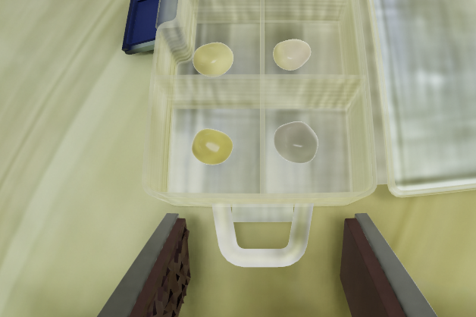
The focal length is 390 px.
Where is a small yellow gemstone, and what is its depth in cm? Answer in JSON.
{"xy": [214, 150], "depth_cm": 12.2}
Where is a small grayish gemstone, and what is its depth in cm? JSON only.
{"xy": [301, 150], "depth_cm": 12.0}
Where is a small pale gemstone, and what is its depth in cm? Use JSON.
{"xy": [295, 57], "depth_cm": 13.3}
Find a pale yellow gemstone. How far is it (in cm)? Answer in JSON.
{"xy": [207, 59], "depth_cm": 13.2}
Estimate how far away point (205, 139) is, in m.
0.123
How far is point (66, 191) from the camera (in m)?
0.126
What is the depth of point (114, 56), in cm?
14.3
